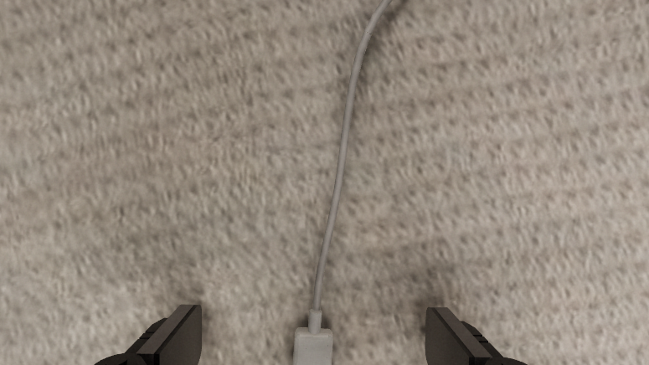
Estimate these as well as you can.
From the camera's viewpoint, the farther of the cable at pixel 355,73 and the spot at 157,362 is the cable at pixel 355,73.
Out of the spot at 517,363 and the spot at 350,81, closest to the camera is the spot at 517,363.
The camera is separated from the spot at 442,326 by 0.12m.
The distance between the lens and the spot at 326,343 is 0.14m.
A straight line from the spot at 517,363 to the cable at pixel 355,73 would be 0.10m long.
